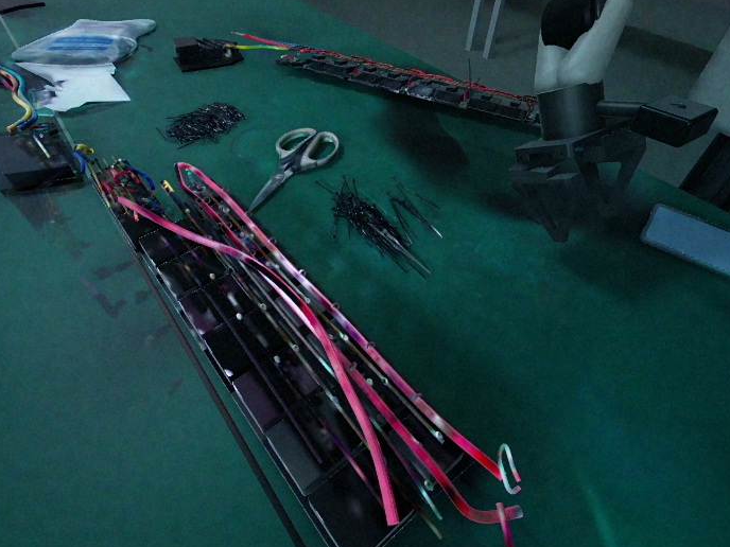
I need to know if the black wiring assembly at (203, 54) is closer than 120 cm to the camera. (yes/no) Yes.
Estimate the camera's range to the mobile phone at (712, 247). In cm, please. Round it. 48 cm.
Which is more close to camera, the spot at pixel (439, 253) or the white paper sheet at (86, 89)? The spot at pixel (439, 253).
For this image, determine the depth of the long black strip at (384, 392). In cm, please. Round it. 33 cm.
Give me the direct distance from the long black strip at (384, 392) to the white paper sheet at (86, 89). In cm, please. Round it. 72 cm.
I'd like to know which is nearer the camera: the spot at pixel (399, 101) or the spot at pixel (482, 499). The spot at pixel (482, 499).
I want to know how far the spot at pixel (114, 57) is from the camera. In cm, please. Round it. 75 cm.
